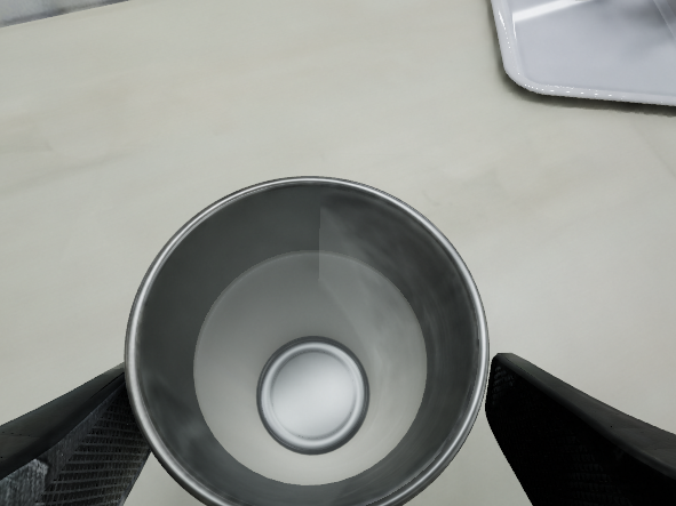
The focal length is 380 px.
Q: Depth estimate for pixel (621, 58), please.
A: It's about 35.1 centimetres away.
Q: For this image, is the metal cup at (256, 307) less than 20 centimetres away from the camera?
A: yes
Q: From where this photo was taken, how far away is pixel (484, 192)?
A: It's roughly 27.4 centimetres from the lens.
